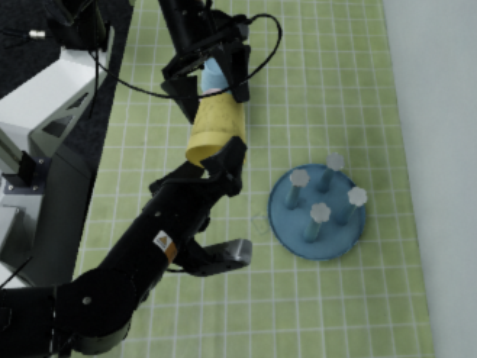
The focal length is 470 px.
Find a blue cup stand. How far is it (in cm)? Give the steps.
Pixel: (334, 223)
Opposite edges: (290, 169), (345, 251)
Span in the image = sqrt((345 - 290)^2 + (251 - 169)^2) = 99 px
Real span: about 18.3 cm
Depth = focal length * real span / span in the image = 470 * 18.3 / 99 = 86.9 cm
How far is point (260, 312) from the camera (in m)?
0.789
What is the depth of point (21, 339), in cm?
37.4
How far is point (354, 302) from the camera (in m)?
0.818
